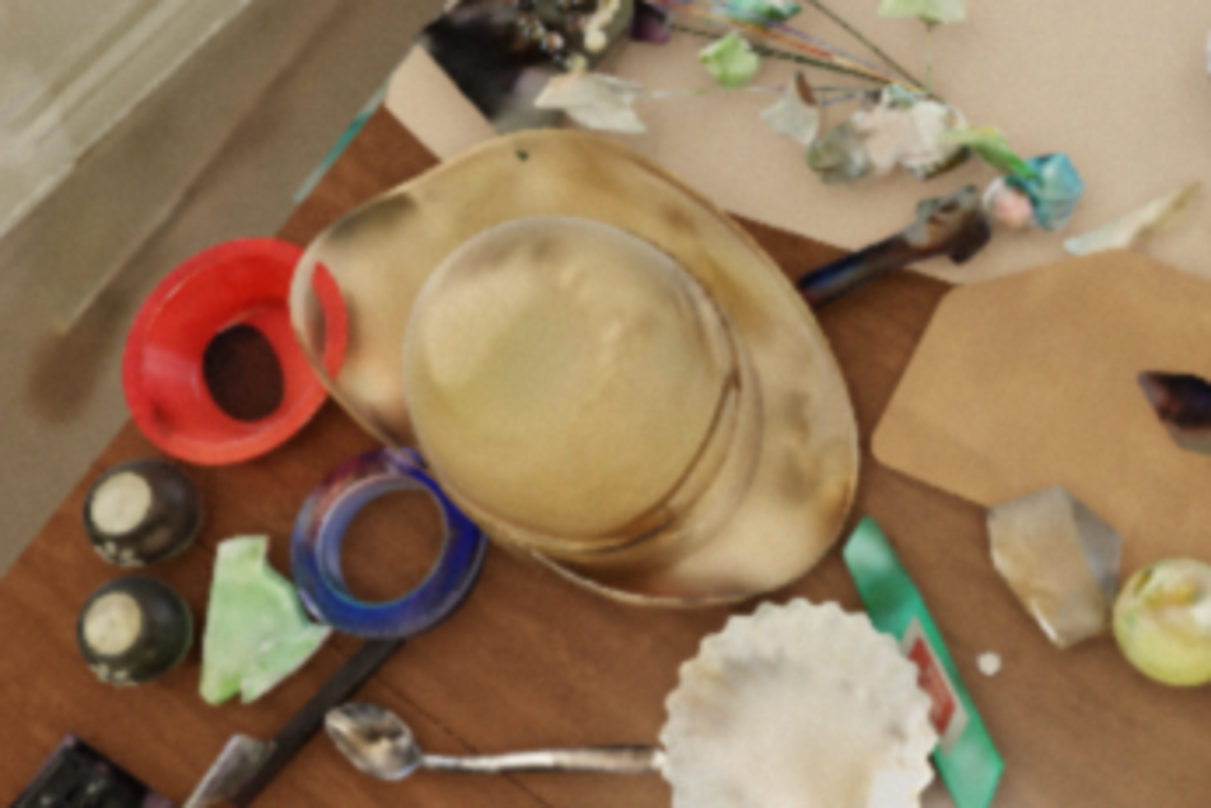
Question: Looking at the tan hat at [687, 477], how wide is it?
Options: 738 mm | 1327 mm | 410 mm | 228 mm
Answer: 228 mm

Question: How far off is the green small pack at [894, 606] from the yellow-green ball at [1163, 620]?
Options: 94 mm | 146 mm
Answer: 146 mm

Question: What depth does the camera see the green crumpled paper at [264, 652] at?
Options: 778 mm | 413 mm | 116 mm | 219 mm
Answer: 778 mm

